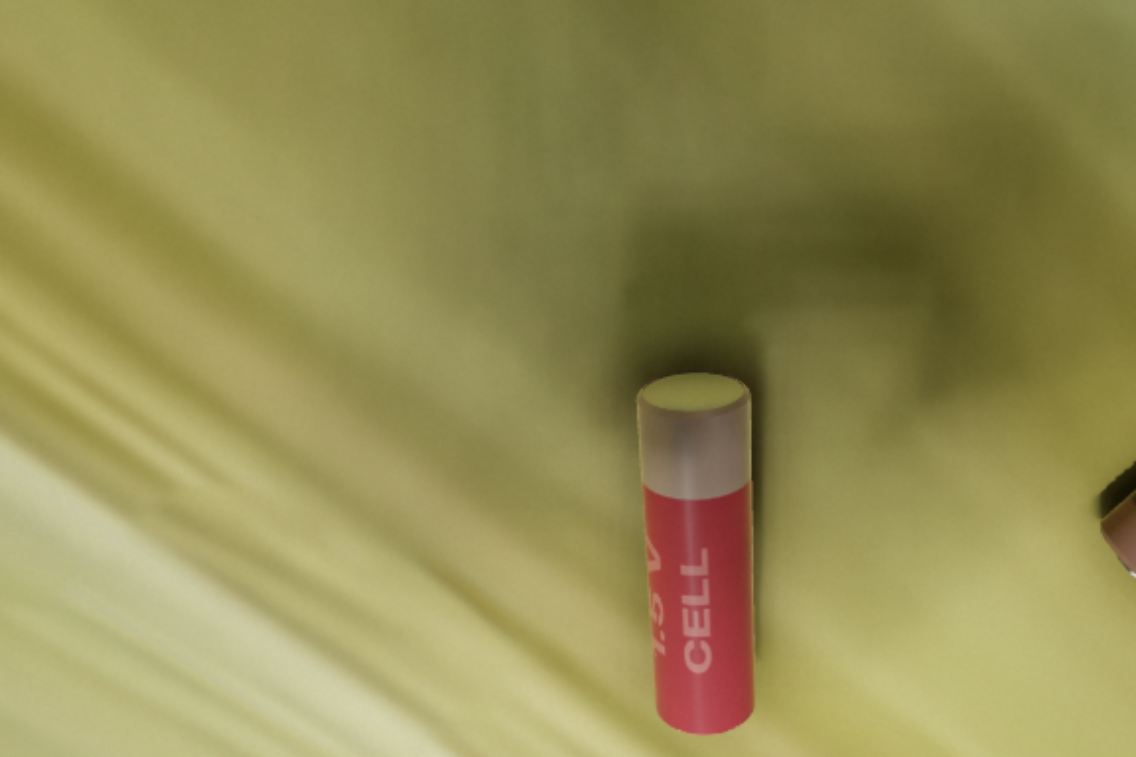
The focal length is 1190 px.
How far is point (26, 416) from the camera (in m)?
0.17
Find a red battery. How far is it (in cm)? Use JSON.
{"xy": [697, 442], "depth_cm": 14.5}
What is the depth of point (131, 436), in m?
0.17
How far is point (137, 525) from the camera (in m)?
0.17
